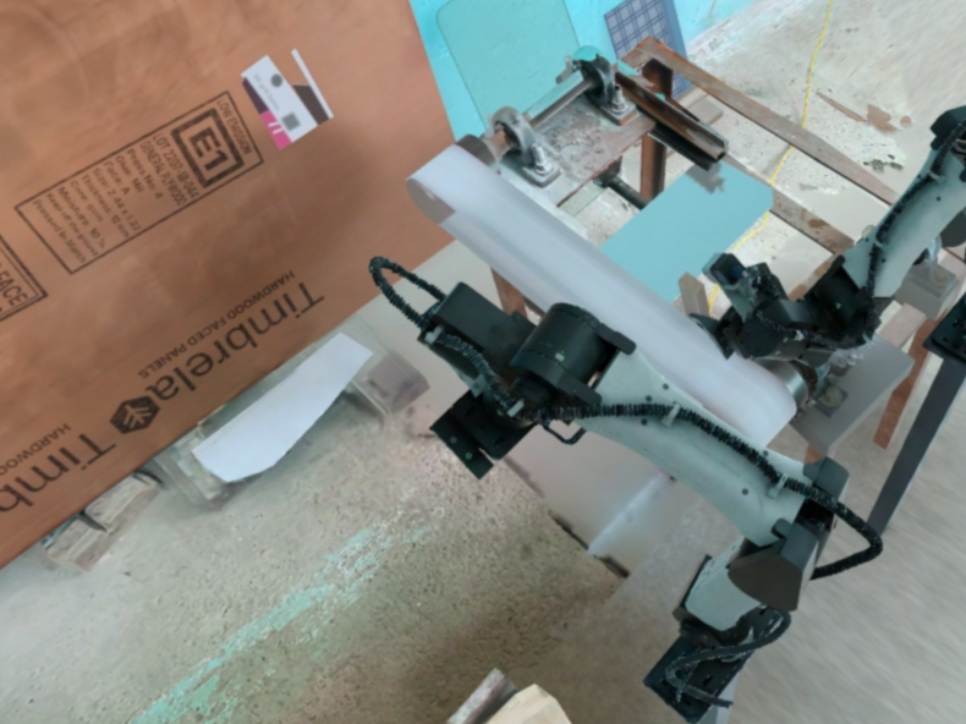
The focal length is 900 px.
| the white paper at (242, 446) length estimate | 0.47 metres |
